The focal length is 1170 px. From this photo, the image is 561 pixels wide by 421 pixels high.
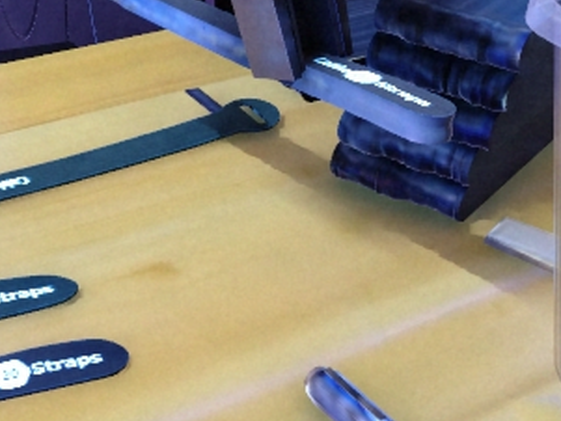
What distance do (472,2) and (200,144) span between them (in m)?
0.151

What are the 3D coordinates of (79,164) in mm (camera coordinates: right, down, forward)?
(-92, -21, 543)

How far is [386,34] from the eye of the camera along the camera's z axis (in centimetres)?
50.7

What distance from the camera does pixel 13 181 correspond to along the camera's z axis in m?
0.526

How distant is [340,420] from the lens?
392 mm

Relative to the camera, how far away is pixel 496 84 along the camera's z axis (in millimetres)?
479

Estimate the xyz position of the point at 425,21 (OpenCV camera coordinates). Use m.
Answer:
(0.060, -0.078, 0.486)

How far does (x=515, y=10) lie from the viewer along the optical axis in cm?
48.6

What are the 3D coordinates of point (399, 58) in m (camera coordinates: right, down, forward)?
(0.051, -0.064, 0.498)

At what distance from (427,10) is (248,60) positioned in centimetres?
8.5

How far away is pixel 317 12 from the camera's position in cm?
44.9

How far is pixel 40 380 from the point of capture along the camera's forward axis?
0.410 meters

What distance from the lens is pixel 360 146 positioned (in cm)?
52.3

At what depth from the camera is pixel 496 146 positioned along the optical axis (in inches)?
19.72
